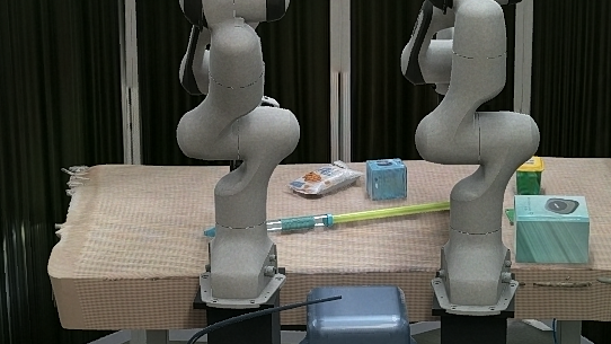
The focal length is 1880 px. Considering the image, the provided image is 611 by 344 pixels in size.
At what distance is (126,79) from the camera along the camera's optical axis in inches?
203.27

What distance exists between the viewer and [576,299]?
13.618 ft

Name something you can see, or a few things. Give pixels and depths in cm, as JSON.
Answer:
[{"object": "white snack bag", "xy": [317, 178], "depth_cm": 458.7}, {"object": "large teal box", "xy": [547, 237], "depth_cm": 411.5}, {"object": "small blue box", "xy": [379, 184], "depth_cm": 451.4}]

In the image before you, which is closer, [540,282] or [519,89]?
[540,282]

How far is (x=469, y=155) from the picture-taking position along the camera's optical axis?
385.5 cm

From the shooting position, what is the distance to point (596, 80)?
199.44 inches

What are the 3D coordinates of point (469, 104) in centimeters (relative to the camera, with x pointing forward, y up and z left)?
(381.1, 13.7, -33.3)

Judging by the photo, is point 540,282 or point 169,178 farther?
point 169,178

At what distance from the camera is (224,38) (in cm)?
371.7

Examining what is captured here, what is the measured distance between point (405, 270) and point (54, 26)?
1.341 m

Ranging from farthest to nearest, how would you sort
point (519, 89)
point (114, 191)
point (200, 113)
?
point (519, 89) → point (114, 191) → point (200, 113)

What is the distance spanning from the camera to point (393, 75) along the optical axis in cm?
516.6

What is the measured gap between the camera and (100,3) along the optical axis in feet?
16.535

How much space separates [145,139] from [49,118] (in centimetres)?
33.6

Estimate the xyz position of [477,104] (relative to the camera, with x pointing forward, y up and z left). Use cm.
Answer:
(381.2, 13.8, -34.9)

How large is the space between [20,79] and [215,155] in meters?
1.148

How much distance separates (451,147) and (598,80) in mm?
1327

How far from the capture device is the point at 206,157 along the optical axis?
392.7 cm
